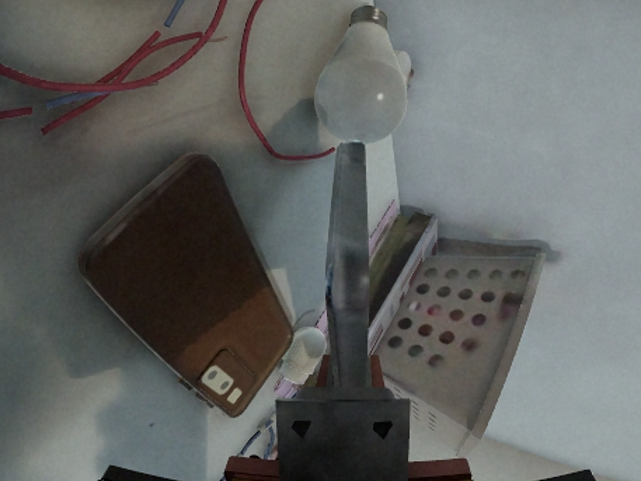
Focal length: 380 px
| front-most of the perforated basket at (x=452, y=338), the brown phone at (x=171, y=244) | brown phone |
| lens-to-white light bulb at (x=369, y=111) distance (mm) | 198 |
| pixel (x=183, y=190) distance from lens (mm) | 160 |
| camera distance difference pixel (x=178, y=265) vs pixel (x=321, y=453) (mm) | 100 |
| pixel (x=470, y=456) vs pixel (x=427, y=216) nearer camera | pixel (x=427, y=216) |
